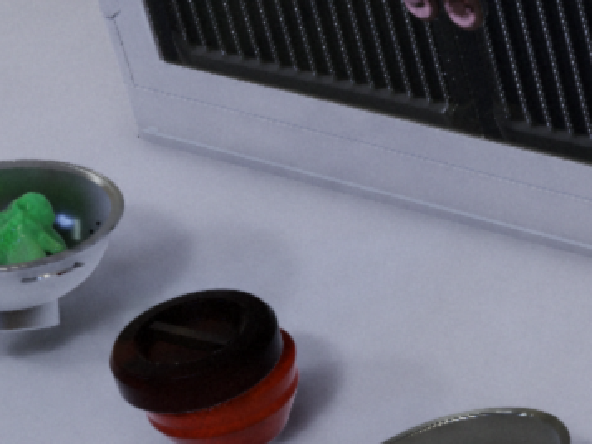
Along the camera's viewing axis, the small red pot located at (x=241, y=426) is 1.67 m out.
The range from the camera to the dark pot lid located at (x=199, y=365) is 1.66 m.
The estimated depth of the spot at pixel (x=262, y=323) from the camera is 1.67 m.
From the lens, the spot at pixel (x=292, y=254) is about 1.81 m away.
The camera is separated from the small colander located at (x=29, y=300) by 1.76 m.
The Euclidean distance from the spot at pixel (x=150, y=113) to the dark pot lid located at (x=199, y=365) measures 0.29 m.
